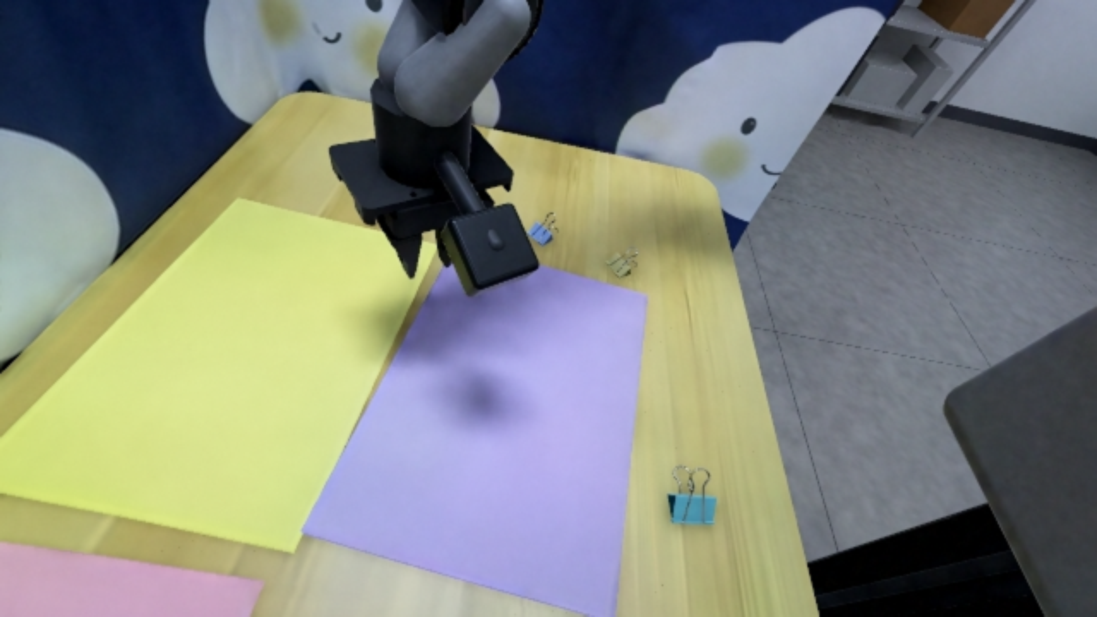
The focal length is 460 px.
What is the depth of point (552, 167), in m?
0.608
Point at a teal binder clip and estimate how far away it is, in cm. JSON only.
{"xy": [688, 515], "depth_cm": 34.0}
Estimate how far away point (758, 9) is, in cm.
50.8
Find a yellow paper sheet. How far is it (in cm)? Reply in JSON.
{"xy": [194, 413], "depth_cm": 33.1}
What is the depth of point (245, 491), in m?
0.305
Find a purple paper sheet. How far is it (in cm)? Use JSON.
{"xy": [460, 473], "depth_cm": 33.6}
